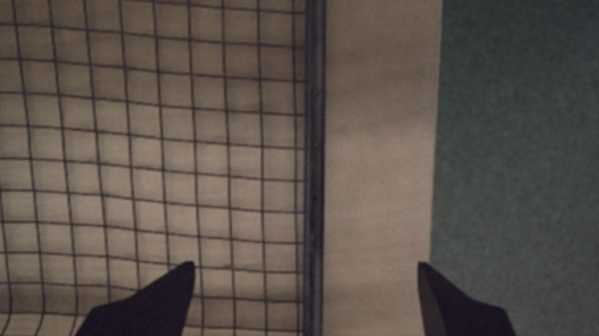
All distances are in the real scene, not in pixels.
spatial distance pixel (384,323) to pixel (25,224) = 14.8 cm.
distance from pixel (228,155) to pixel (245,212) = 2.4 cm.
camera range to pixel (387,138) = 24.8 cm.
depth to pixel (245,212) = 25.7 cm.
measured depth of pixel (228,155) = 24.9 cm.
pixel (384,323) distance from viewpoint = 26.5 cm.
